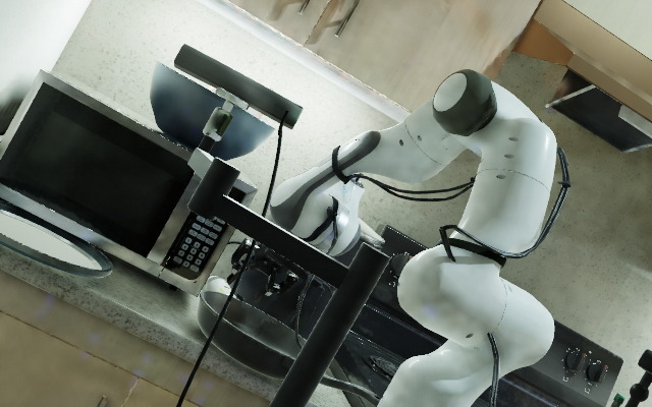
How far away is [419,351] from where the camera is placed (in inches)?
80.55

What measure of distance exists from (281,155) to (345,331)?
1196 millimetres

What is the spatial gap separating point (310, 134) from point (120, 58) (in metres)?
0.490

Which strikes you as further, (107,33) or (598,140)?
(598,140)

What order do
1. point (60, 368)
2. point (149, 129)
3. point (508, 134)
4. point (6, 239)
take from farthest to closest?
point (149, 129), point (60, 368), point (6, 239), point (508, 134)

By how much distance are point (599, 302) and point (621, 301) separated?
67 millimetres

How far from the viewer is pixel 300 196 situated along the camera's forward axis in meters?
1.464

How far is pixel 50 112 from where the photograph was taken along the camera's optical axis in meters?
1.564

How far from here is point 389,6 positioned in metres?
1.743

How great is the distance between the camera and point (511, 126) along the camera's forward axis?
3.944 feet

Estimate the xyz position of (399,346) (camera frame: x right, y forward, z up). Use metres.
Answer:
(0.184, 2.035, -0.356)

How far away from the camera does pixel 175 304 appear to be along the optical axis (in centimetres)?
163.0

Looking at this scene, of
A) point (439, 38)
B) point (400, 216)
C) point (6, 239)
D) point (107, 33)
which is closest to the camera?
point (6, 239)

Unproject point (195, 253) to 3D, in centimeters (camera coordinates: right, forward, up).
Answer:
(-26.4, 164.9, -10.2)

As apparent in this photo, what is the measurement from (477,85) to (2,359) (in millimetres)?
929

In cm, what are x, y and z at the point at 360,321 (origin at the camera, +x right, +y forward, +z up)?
(8.4, 200.8, -28.8)

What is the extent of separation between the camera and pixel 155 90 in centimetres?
168.0

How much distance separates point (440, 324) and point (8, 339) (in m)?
0.781

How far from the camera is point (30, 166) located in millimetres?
1570

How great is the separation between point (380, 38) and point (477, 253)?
0.774m

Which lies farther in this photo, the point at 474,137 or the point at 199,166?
the point at 474,137

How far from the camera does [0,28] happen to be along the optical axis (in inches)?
48.72

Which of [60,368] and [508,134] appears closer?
[508,134]
